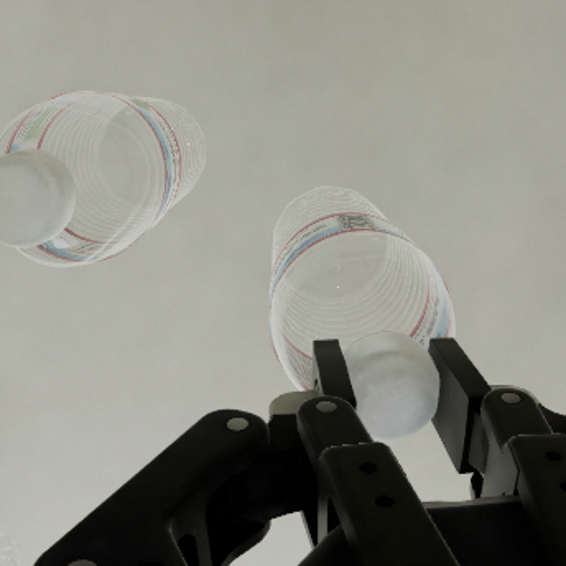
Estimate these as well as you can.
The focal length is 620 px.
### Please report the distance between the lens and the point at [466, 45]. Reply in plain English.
In this image, the depth of the point at [466, 45] is roughly 338 millimeters.

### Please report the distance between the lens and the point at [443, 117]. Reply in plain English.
In this image, the depth of the point at [443, 117] is roughly 349 millimeters.

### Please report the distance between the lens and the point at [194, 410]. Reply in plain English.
In this image, the depth of the point at [194, 410] is roughly 394 millimeters.

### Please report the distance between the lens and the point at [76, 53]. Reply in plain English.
In this image, the depth of the point at [76, 53] is roughly 334 millimeters.

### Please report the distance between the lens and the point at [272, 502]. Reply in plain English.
In this image, the depth of the point at [272, 502] is roughly 116 millimeters.

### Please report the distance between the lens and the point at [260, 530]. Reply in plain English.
In this image, the depth of the point at [260, 530] is roughly 119 millimeters.

